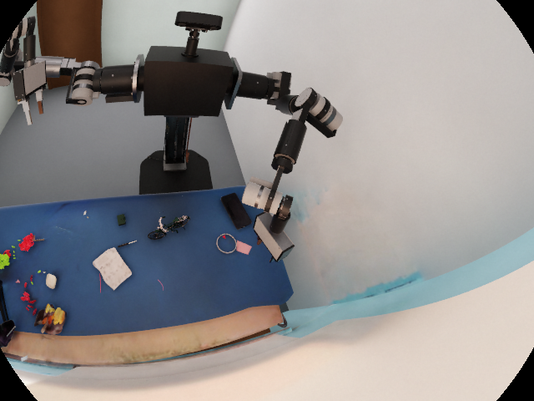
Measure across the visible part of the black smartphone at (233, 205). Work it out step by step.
True size ≈ 16.4 cm
Edges: (227, 194), (244, 226)
Size in the image = √((244 - 227)² + (226 - 194)²) = 36 px
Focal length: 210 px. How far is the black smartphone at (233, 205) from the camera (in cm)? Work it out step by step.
Distance from the camera = focal length × true size / size in the image = 210 × 16.4 / 36 = 95.7 cm
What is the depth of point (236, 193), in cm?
97.7
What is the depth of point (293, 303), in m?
1.456
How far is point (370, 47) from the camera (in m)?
0.665
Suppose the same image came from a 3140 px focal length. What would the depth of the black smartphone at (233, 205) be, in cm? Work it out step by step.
Distance from the camera = focal length × true size / size in the image = 3140 × 16.4 / 36 = 1430.4 cm
